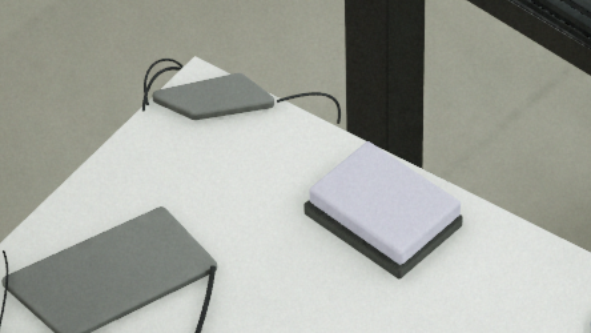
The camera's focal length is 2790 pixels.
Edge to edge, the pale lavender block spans 0.09 m.
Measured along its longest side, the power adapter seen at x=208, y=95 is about 0.08 m.
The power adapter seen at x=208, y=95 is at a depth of 2.07 m.
